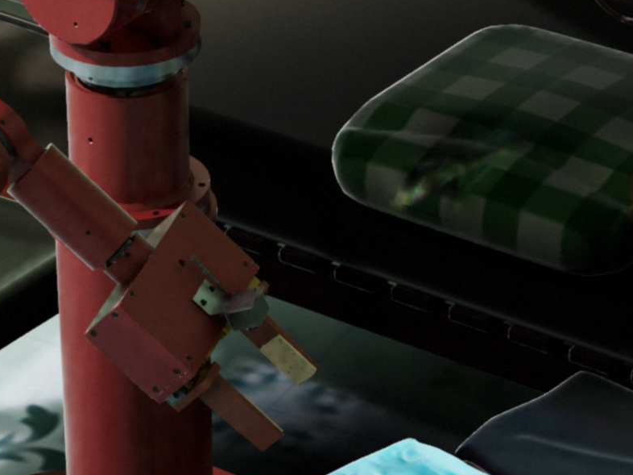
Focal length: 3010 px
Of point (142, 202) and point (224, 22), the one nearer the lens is point (142, 202).
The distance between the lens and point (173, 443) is 2.59 metres.
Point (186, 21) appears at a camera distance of 2.45 metres.
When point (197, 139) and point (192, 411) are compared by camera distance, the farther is point (197, 139).
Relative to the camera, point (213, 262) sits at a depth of 2.17 metres.
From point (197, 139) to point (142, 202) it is 0.75 metres.
